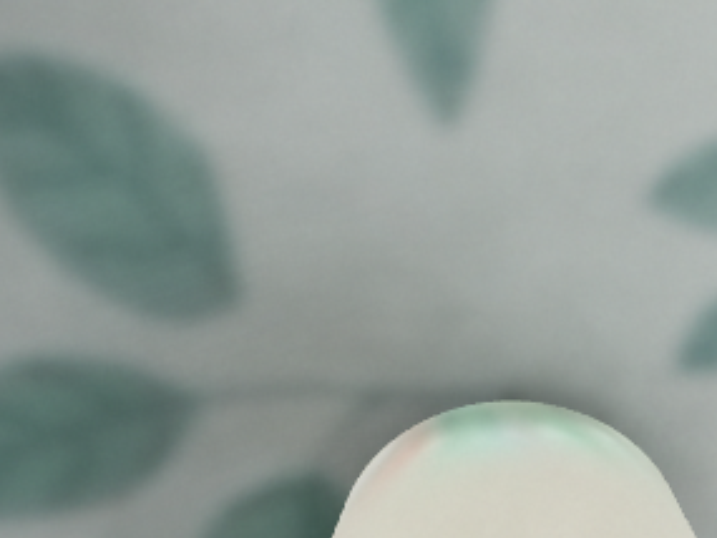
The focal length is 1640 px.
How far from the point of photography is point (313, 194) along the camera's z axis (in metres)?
0.22

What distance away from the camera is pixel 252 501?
0.790ft

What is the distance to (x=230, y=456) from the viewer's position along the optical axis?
23.8 cm

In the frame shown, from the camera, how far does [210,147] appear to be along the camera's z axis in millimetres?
221

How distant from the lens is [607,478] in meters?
0.21

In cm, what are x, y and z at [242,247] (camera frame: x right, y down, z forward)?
(-1.6, -0.3, 22.6)

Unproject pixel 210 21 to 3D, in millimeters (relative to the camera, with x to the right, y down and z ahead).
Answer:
(-19, -32, 214)

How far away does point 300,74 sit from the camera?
0.22 m

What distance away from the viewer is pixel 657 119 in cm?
21.6

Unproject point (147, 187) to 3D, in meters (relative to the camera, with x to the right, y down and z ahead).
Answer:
(-0.028, -0.011, 0.223)

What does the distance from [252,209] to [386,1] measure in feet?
0.11

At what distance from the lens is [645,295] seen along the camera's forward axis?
0.23m

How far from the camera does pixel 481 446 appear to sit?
216mm

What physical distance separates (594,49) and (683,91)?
0.01m
